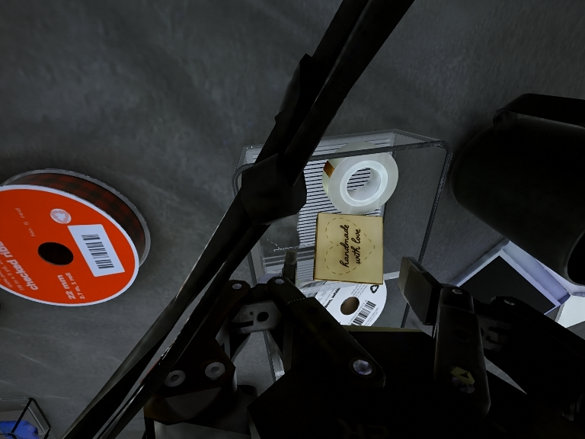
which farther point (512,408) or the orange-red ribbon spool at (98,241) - The orange-red ribbon spool at (98,241).
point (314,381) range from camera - 7.1 centimetres.
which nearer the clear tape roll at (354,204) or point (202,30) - Point (202,30).
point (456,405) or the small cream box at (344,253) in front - Point (456,405).
